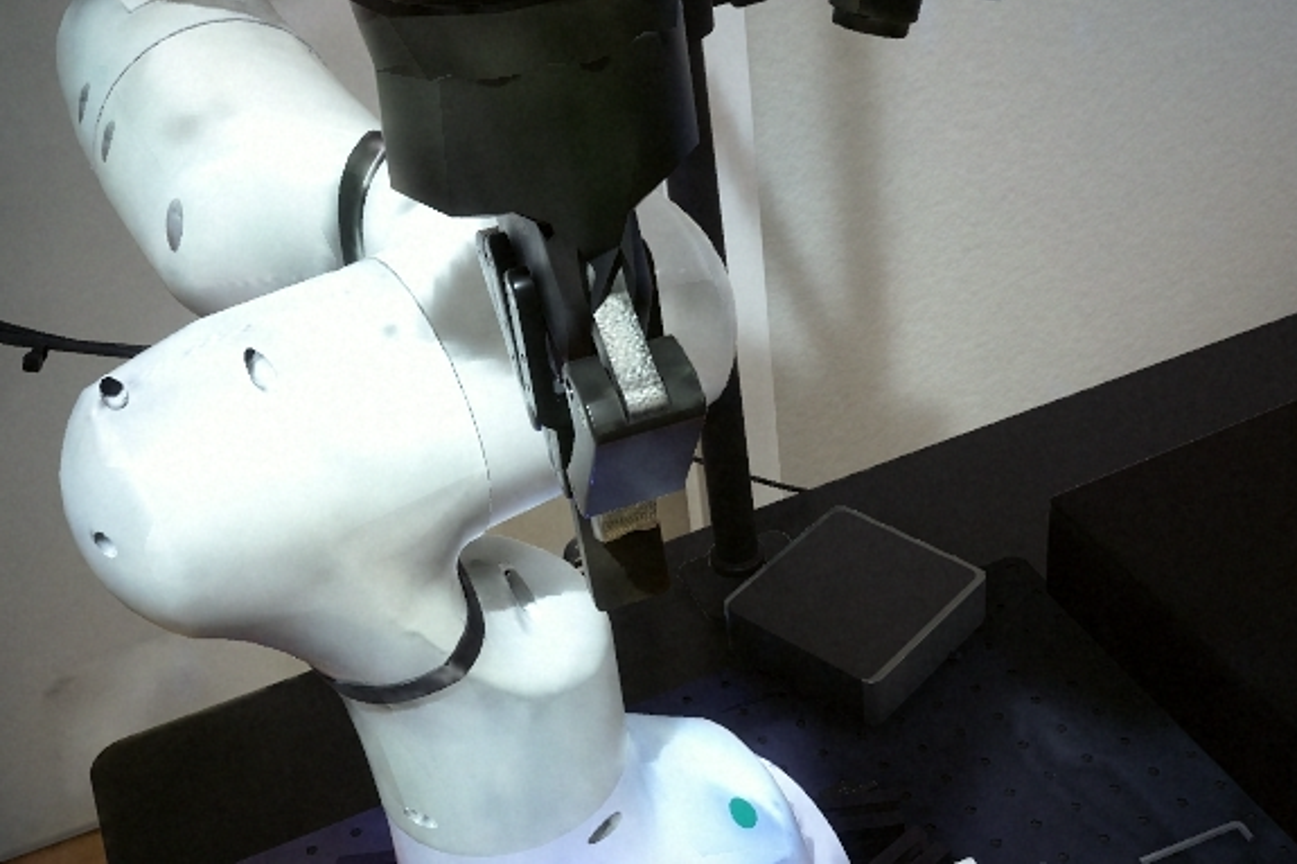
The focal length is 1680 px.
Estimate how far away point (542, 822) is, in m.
0.683
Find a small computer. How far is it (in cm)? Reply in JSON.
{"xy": [835, 644], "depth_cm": 96.9}
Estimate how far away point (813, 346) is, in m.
1.772
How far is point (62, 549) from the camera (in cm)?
171.5
